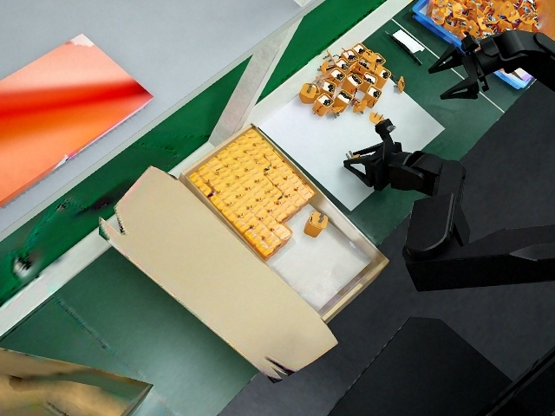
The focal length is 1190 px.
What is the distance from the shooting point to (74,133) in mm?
1692

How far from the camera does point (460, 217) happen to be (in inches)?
86.51

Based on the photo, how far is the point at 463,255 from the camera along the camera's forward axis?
6.778 feet

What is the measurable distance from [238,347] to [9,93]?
24.59 inches

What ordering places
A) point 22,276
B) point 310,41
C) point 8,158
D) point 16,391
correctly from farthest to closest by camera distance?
point 310,41 > point 22,276 > point 16,391 > point 8,158

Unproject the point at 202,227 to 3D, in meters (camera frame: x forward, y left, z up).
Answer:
(2.175, 0.137, -0.036)

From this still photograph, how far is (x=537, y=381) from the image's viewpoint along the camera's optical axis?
243.6 centimetres

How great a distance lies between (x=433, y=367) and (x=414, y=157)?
2.412 feet

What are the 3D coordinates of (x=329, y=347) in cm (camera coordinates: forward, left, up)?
(212.3, -9.2, -24.9)

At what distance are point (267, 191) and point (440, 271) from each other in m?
0.394

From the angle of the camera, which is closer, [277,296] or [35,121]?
[35,121]

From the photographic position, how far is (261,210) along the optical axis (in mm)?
2267

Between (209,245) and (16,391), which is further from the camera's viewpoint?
(209,245)

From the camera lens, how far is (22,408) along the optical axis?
1895mm

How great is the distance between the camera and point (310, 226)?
2300mm

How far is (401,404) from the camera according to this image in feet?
9.280

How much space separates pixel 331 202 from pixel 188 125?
0.337 meters
